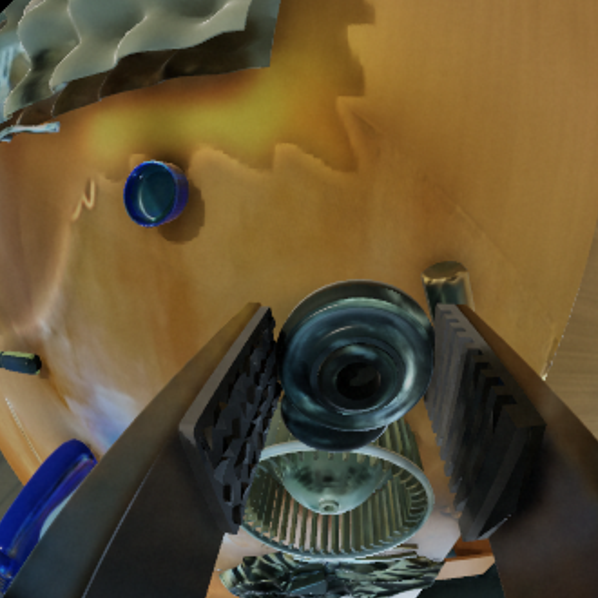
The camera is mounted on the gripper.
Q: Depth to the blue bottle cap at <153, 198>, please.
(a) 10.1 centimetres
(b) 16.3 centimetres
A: (b)
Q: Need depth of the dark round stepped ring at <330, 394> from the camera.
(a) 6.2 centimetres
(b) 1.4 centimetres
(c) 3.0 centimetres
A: (a)
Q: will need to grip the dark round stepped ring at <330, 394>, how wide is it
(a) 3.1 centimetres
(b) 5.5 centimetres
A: (a)
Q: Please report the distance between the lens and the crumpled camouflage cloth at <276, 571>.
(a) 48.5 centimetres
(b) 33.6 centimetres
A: (b)
